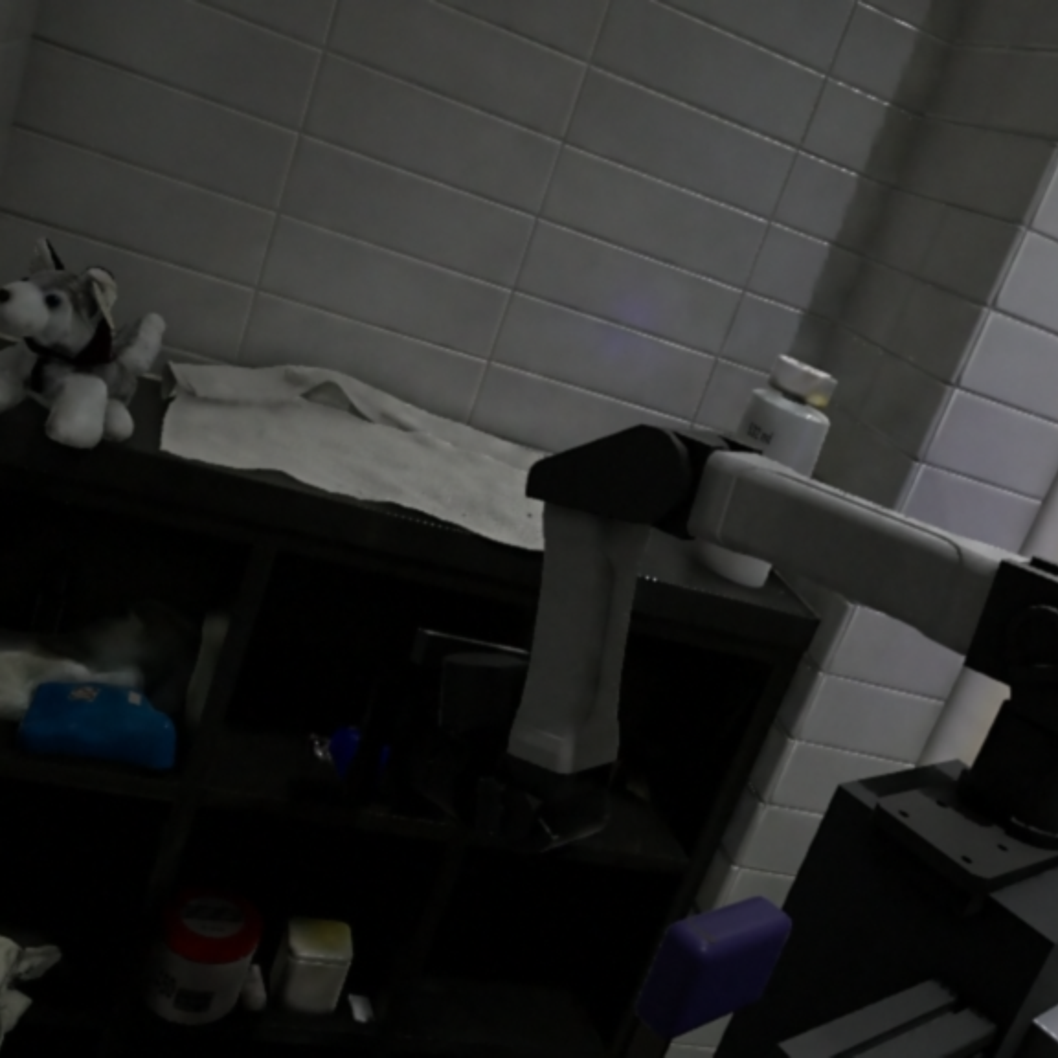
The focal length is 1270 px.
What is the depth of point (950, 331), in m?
1.16
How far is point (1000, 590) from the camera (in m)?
0.68
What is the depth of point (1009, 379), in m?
1.16
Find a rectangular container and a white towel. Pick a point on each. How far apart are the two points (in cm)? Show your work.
Rectangular container: at (316, 990), depth: about 125.9 cm
White towel: at (489, 478), depth: about 117.7 cm
Difference across the image: about 53.6 cm
Depth difference = 125.9 - 117.7 = 8.2 cm
Distance = sqrt(difference across the image^2 + depth difference^2) = sqrt(53.6^2 + 8.2^2) = 54.2 cm
